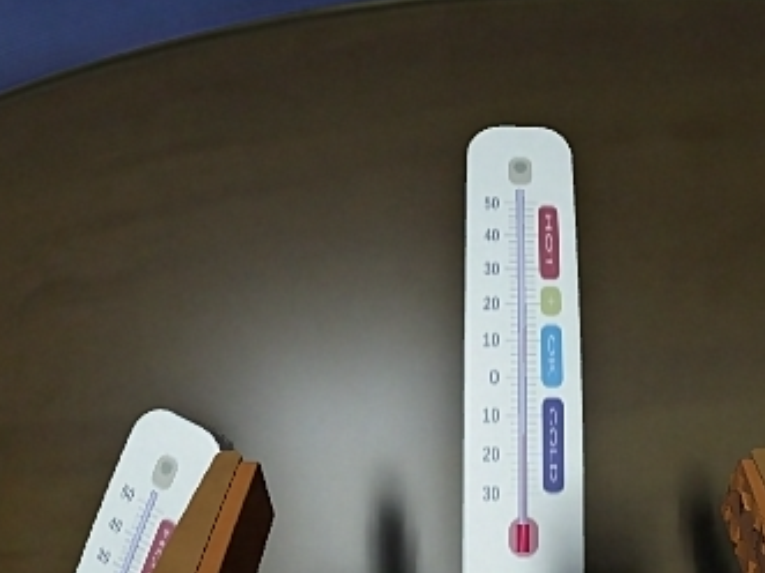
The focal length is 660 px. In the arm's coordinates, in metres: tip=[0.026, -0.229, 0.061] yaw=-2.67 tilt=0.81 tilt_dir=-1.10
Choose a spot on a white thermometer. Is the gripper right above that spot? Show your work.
White thermometer: pixel (532, 393)
Where the gripper would land: (491, 500)
Gap right in the picture ≈ 0.011 m
Gap up in the picture ≈ 0.027 m
Picture right, in the arm's axes = (cos(yaw), sin(yaw)) = (cos(-2.67), sin(-2.67)) = (-0.891, -0.454)
Picture up, in the arm's axes = (-sin(yaw), cos(yaw)) = (0.454, -0.891)
Move = gap right × picture right + gap up × picture up = 0.011 × (-0.891, -0.454) + 0.027 × (0.454, -0.891) = (0.002, -0.029) m
Goal = tip + move = (0.026, -0.229) + (0.002, -0.029) = (0.028, -0.258) m
Length of the move = √(0.002² + (-0.029)²) = 0.029 m
Lined up (within 0.02 m)? 0.029 ≥ 0.02, so no
